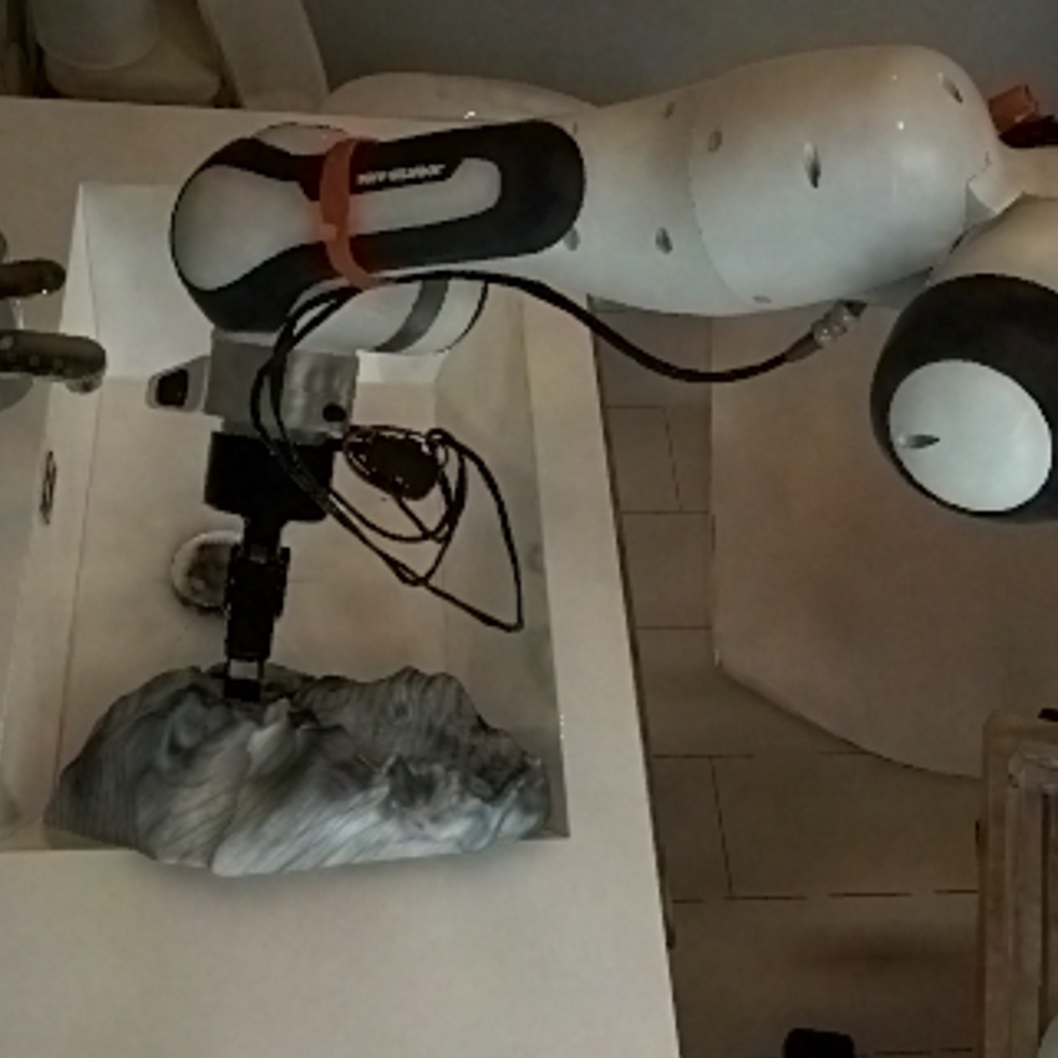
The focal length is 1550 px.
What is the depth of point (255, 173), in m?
0.775
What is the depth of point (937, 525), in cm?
226.1
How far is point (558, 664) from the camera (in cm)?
98.8
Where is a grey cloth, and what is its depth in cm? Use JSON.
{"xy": [410, 792], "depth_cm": 88.5}
